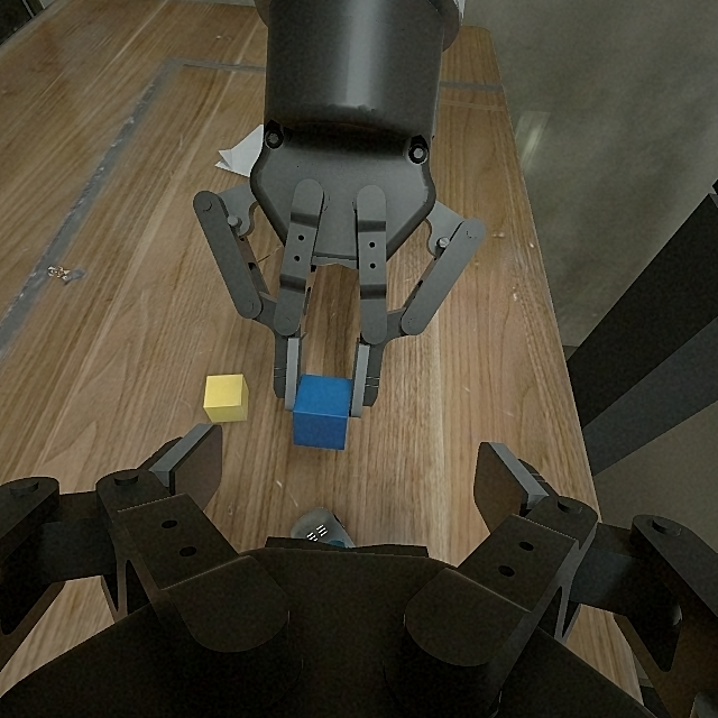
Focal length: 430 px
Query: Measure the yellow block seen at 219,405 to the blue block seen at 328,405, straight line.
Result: Best guess: 13.2 centimetres.
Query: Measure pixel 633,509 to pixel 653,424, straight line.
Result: Best guess: 60.0 centimetres.
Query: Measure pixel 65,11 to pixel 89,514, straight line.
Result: Best guess: 94.5 centimetres.
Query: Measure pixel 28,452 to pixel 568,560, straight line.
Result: Best guess: 35.4 centimetres.
